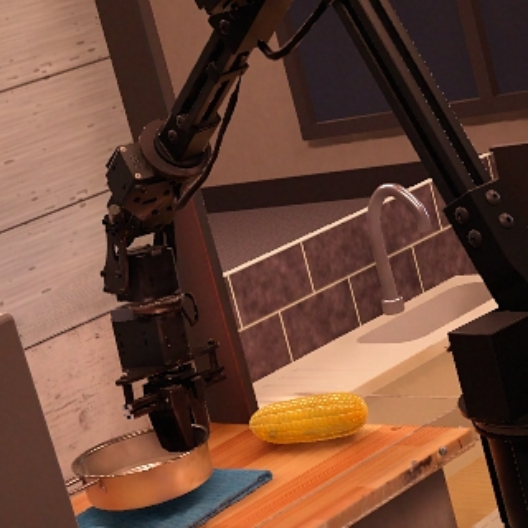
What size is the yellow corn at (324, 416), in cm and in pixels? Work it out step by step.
Actual size ≈ 8.8 cm
Edges: (250, 427), (367, 410)
Size in the image = √((367 − 250)² + (427 − 410)²) = 118 px
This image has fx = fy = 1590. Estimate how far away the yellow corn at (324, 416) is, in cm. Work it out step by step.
Distance = focal length × actual size / size in the image = 1590 × 8.8 / 118 = 118.6 cm
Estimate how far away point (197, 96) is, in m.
1.006
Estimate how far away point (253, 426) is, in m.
1.170
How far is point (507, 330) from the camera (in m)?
0.795
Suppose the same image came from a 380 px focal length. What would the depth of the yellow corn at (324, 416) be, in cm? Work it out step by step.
Distance = focal length × actual size / size in the image = 380 × 8.8 / 118 = 28.3 cm
